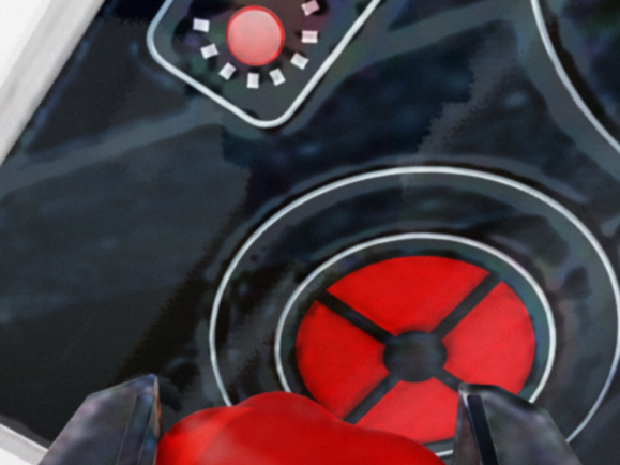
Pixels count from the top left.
**Does the surface at [408, 444] lie beyond 1.7 inches of the camera? Return JSON.**
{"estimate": true}

**How far into the scene is the surface at [457, 41], counting from the camera? Report lengths in inches. Return JSON.**
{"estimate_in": 6.3}

**Which object lies further away from the lens, the surface at [191, 177] or the surface at [291, 424]? Return JSON.**
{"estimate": "surface at [191, 177]"}

